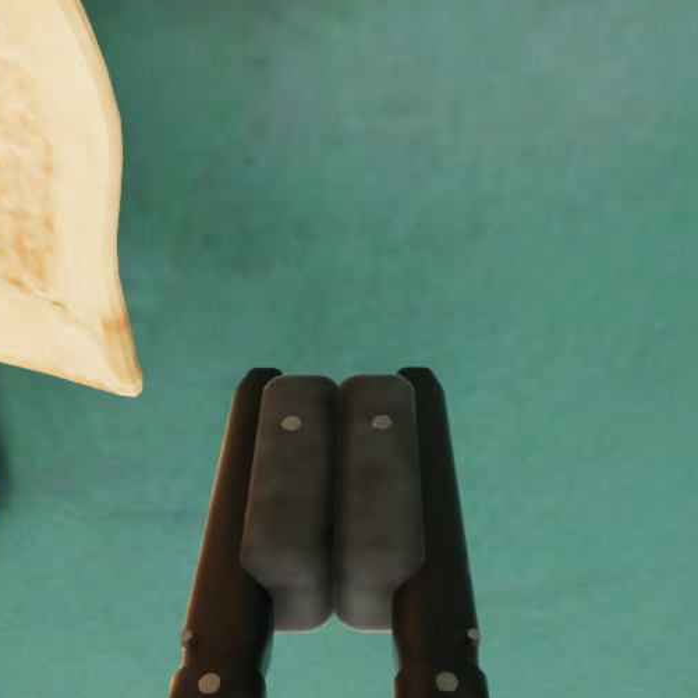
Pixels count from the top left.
The image puts the surface at 636,560 at a depth of 25.2 cm.
Measured from the camera, the closer of the surface at 388,684 and the surface at 309,417 is the surface at 309,417.
The scene depth at the surface at 91,258 is 12.2 cm.
The camera sees the surface at 177,202 at a depth of 18.7 cm.
Going straight from the surface at 309,541 to the surface at 636,560 covers 17.6 cm.
